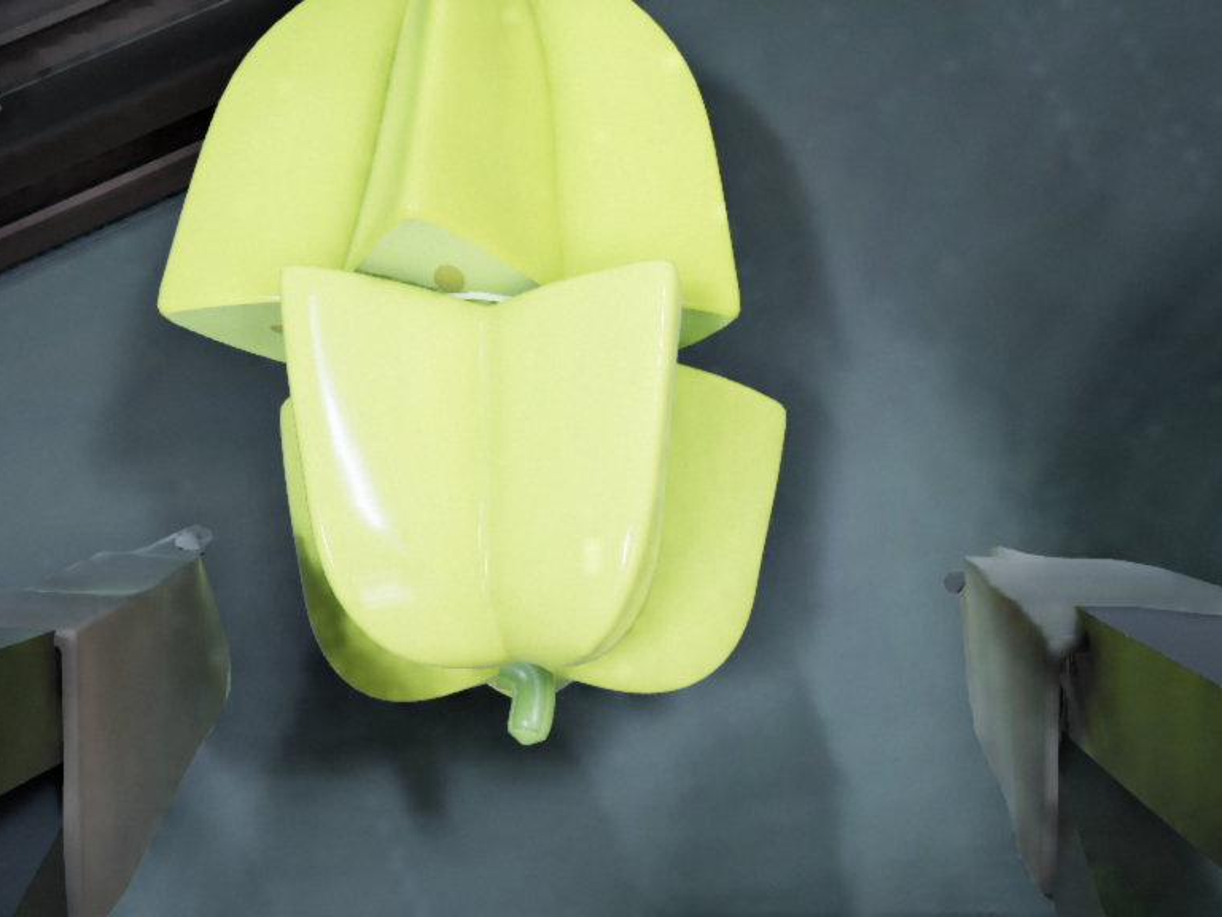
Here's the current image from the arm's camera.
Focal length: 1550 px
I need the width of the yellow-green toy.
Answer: It's about 4.5 cm across.
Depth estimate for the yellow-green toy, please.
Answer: 12.6 cm, roughly.
